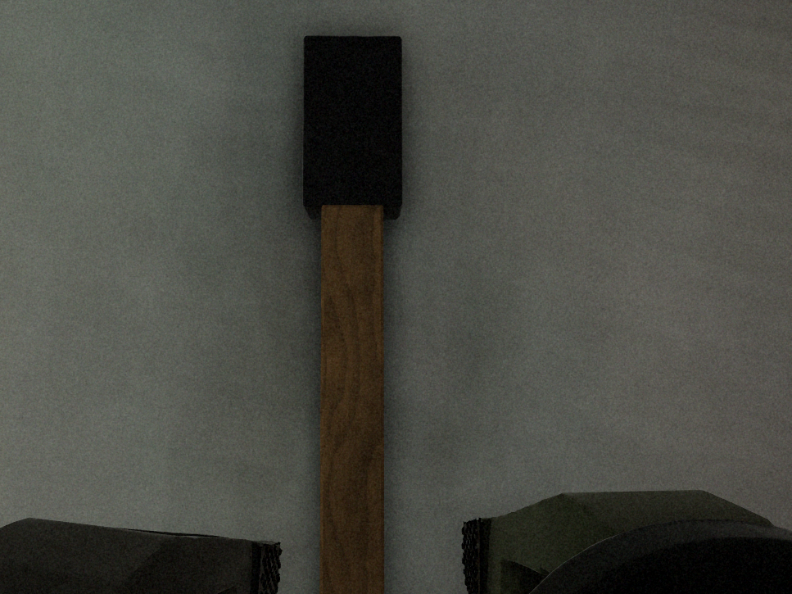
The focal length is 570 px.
> How far is the bar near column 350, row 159 from where the picture was taken? Use inches.
5.8 in.
> Quick check: fingertips to pixel column 467, row 395, along the approach axis, how far? Use inches.
1.4 in.
> Check whether the end effector's approach axis comes within 0.86 in of pixel column 467, row 395. Answer yes or no.
No.
